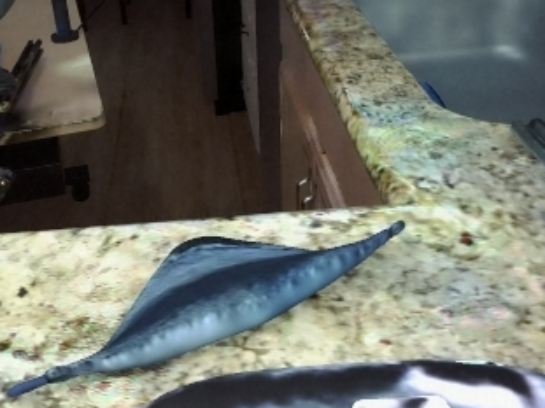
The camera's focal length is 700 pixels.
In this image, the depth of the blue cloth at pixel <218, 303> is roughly 44cm.
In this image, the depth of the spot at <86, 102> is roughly 114cm.
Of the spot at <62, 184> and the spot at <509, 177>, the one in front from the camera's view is the spot at <509, 177>.
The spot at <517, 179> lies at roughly 64cm from the camera.
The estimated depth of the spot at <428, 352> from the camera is 46cm.
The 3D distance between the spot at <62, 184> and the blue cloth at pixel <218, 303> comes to 126cm.
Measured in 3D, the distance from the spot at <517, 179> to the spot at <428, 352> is 24cm.
